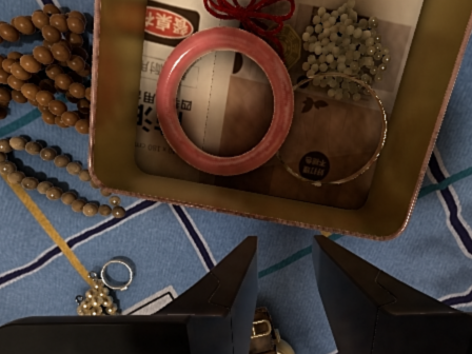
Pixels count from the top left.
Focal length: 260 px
Depth-wise, of the pink bangle near column 243, row 38 and the bead bracelet near column 48, row 156, the nearer is the pink bangle.
The real-world width of the pink bangle near column 243, row 38 is close to 3.0 inches.
